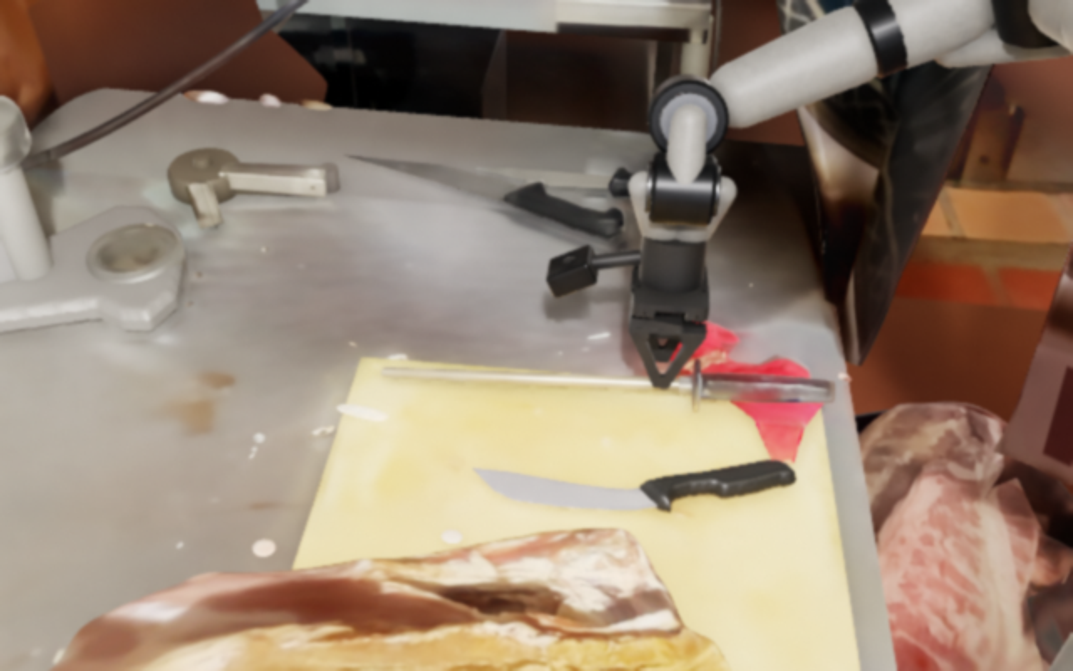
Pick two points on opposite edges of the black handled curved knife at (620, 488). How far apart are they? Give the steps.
Real span ≈ 25.5 cm
Edges: (496, 492), (792, 484)
Apparent span = √((792 - 496)² + (492 - 484)²) = 296 px
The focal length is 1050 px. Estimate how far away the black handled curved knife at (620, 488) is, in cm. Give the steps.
Distance from the camera = focal length × real span / apparent span = 1050 × 25.5 / 296 = 90.5 cm
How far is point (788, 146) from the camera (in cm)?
140.8
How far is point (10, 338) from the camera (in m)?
1.079
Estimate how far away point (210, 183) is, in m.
1.232
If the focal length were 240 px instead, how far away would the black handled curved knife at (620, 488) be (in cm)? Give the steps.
Distance from the camera = focal length × real span / apparent span = 240 × 25.5 / 296 = 20.7 cm
